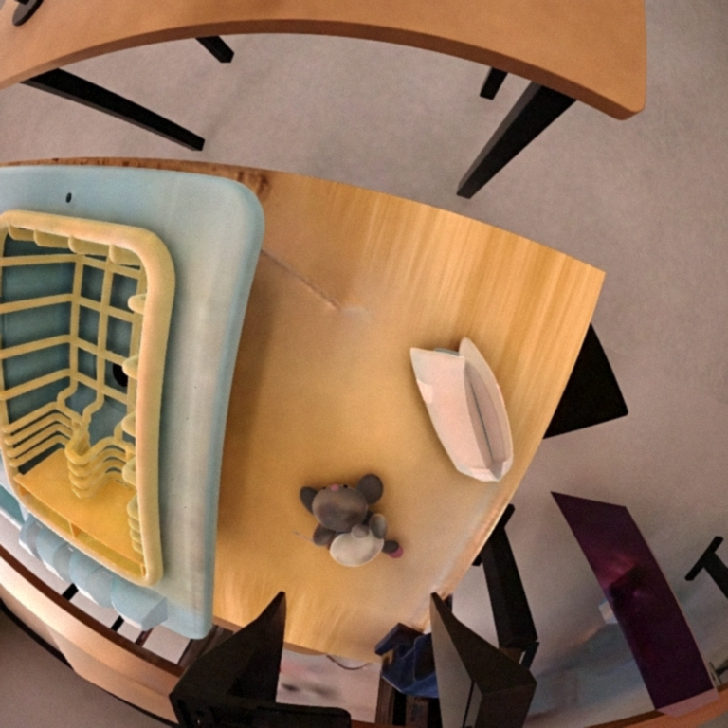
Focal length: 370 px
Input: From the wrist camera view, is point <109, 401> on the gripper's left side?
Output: Yes.
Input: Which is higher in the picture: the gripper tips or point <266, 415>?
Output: Point <266, 415>.
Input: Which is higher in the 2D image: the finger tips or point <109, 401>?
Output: Point <109, 401>.
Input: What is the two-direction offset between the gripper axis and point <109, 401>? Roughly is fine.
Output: Left 16 cm, then up 10 cm.
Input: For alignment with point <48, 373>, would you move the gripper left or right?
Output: Left.
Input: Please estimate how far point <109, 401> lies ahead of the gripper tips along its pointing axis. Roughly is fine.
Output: About 3 cm.
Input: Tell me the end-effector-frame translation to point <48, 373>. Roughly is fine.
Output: Left 20 cm, then up 12 cm, then forward 1 cm.
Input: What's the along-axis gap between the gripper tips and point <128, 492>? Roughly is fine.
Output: About 2 cm.
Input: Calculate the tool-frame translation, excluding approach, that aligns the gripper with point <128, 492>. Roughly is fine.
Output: Left 14 cm, then up 4 cm.
